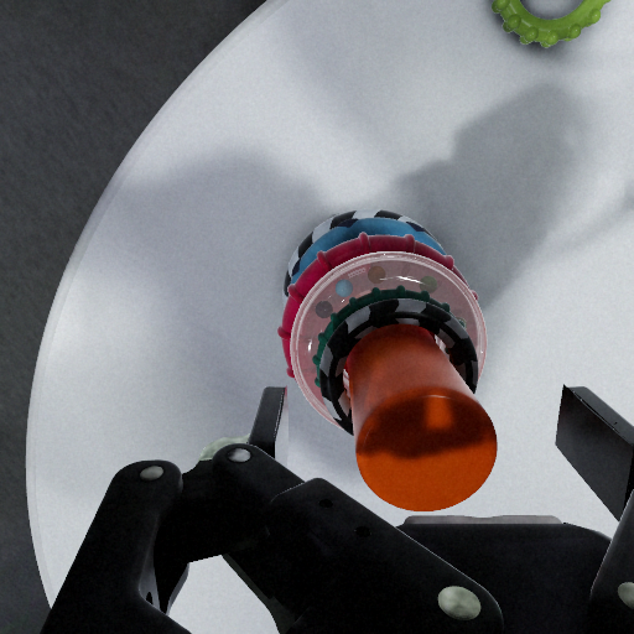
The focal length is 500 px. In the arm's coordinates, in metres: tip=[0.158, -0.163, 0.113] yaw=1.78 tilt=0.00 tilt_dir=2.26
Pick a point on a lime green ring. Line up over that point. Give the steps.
Lime green ring: pixel (508, 11)
Spot straight below the gripper: (372, 293)
Gap right in the picture ≈ 0.070 m
Gap up in the picture ≈ 0.153 m
Picture right, in the arm's axes = (cos(yaw), sin(yaw)) = (cos(1.78), sin(1.78)) = (-0.208, 0.978)
Picture up, in the arm's axes = (-sin(yaw), cos(yaw)) = (-0.978, -0.208)
Move = gap right × picture right + gap up × picture up = 0.070 × (-0.208, 0.978) + 0.153 × (-0.978, -0.208) = (-0.164, 0.037) m
Goal = tip + move = (0.158, -0.163) + (-0.164, 0.037) = (-0.006, -0.126) m
Distance to move = √((-0.164)² + 0.037²) = 0.168 m
Lined up before moving (within 0.02 m)? 0.168 ≥ 0.02, so no
